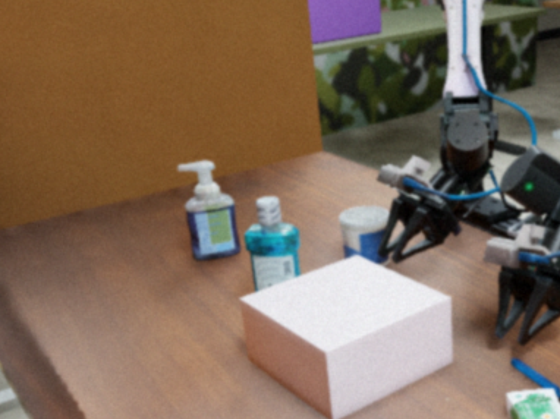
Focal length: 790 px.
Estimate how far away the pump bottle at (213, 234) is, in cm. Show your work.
Actual span ≈ 10.3 cm
Endpoints: (208, 200), (217, 259)
Apparent span = sqrt((217 - 208)^2 + (259 - 200)^2) = 60 px
Distance = focal length * actual span / apparent span = 790 * 10.3 / 60 = 135.6 cm
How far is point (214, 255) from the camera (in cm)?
133.5
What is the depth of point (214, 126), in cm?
171.9
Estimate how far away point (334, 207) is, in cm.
154.1
